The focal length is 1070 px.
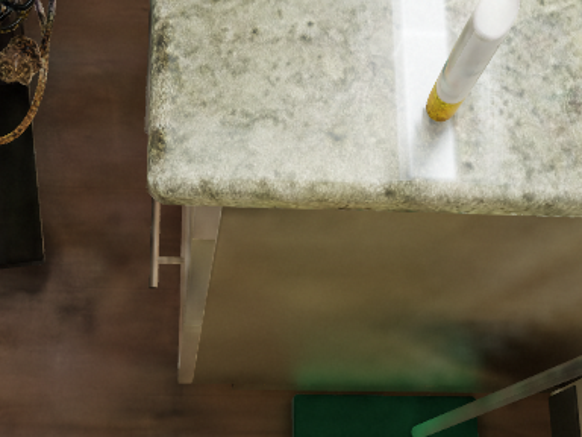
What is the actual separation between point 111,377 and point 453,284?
649 mm

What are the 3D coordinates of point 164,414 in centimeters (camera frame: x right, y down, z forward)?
(-17.3, 26.8, 146.2)

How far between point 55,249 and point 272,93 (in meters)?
0.889

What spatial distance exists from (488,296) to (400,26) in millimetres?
375

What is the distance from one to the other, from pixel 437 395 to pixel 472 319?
435 millimetres

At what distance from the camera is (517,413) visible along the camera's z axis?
1.522 m

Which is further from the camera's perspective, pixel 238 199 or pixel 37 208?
pixel 37 208

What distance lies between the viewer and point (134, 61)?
1.630 metres

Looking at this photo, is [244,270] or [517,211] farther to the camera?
[244,270]

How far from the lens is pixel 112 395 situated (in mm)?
1462

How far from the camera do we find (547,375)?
112.2 cm

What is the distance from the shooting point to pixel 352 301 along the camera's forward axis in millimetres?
1032

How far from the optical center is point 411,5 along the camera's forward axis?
2.410 ft

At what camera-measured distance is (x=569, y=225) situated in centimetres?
82.3

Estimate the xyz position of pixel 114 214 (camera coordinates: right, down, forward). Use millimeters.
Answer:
(-255, -5, 1546)

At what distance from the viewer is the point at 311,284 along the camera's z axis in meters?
0.975

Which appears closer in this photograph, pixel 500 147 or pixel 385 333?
pixel 500 147
